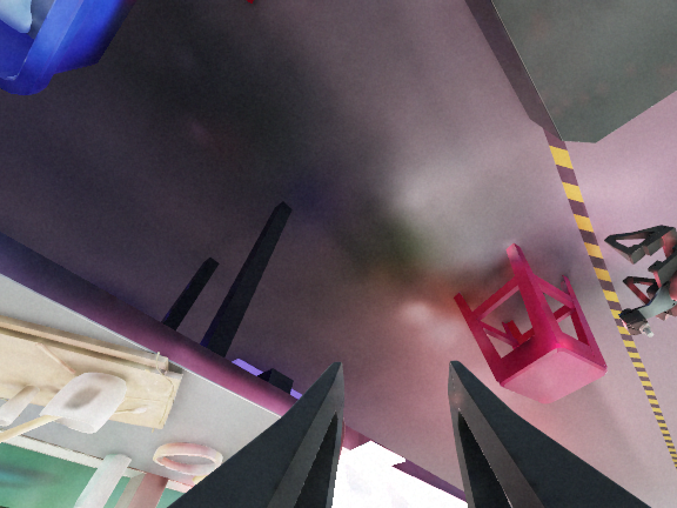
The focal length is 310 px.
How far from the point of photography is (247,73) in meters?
0.937

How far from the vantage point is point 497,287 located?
131.6cm

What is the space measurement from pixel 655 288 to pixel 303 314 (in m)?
1.347

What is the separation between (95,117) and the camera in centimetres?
108.3

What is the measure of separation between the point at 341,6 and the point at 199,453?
3.262ft

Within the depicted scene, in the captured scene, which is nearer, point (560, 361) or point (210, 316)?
point (560, 361)

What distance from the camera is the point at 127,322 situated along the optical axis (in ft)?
1.038

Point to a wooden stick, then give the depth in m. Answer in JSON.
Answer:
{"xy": [22, 427], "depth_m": 0.285}

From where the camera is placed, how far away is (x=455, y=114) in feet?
2.997

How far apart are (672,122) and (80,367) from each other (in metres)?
1.480

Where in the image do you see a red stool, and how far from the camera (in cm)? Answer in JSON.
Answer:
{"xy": [536, 372], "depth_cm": 93.7}

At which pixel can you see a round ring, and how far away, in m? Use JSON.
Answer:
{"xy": [179, 450], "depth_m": 0.437}

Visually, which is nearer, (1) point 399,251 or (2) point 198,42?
(2) point 198,42

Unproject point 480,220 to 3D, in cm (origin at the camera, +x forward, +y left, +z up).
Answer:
(112.3, -55.7, 13.0)

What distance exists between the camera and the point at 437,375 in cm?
178.7

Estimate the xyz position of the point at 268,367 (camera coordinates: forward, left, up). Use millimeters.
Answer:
(1877, 381, -661)

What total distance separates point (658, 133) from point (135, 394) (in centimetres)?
143.7

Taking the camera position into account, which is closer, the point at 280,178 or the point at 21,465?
the point at 21,465

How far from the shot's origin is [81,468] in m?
0.543

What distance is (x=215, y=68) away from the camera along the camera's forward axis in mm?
943
